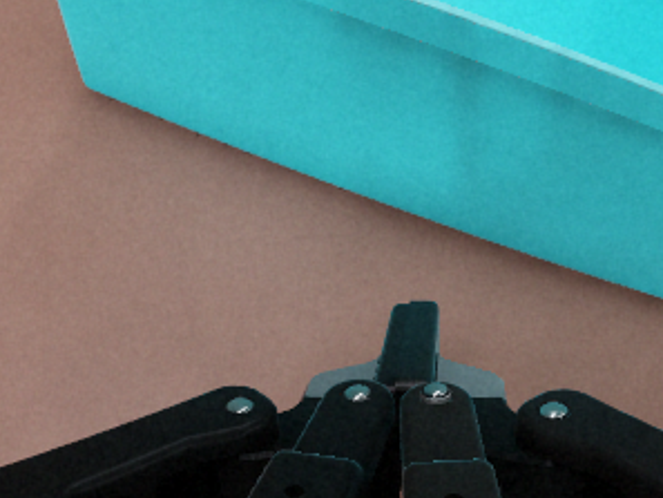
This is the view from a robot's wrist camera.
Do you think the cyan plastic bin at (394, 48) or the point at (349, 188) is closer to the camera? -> That's the cyan plastic bin at (394, 48).
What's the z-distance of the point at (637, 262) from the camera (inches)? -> 8.7 in.
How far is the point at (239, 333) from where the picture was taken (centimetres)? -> Its depth is about 21.9 cm.
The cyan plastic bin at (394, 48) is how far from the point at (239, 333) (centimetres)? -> About 10.6 cm apart.
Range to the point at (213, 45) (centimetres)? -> Around 20.5 cm.
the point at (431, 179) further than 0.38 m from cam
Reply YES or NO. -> NO.
